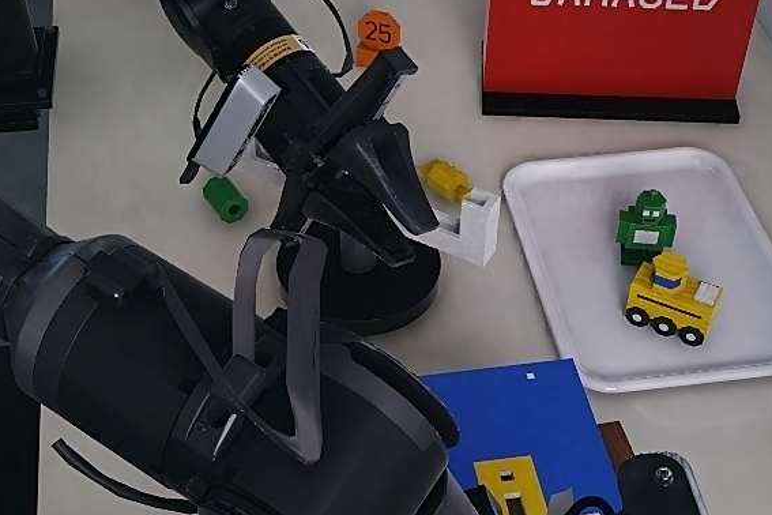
<question>Not the length, the width: how wide is the moon buggy? (Unit: millimetres)</question>
<answer>67 mm.</answer>
<question>what depth is the moon buggy at
(Unit: millimetres)</question>
<answer>940 mm.</answer>
<question>Tell me how far it is between the green cylinder near (x=228, y=198) and the moon buggy near (x=661, y=279). (Unit: millimetres)</question>
<answer>354 mm.</answer>
